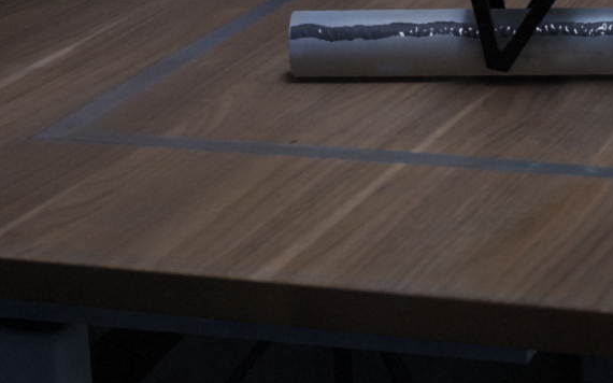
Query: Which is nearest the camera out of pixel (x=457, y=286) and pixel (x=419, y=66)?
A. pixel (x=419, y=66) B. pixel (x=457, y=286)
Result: B
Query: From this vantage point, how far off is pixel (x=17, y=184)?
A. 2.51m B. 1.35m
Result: B
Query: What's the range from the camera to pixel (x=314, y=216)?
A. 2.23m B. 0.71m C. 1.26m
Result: C
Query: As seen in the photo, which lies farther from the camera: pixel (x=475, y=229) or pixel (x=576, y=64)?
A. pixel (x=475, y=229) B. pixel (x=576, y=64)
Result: B
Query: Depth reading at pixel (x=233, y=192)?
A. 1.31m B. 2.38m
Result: A
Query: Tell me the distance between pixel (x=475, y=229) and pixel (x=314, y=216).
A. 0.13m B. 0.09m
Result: B
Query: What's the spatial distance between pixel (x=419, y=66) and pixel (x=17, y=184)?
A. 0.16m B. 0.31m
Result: B
